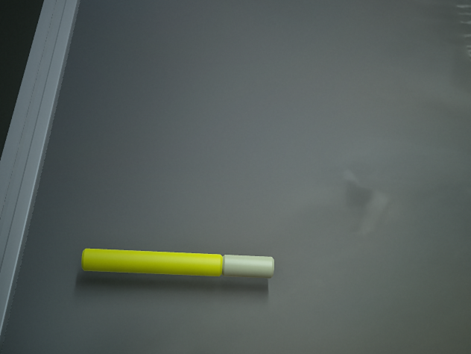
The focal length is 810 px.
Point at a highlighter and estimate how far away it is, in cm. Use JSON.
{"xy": [181, 267], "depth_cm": 54.4}
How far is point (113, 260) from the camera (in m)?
0.539
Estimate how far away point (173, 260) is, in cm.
54.4
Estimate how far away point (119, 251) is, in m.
0.544
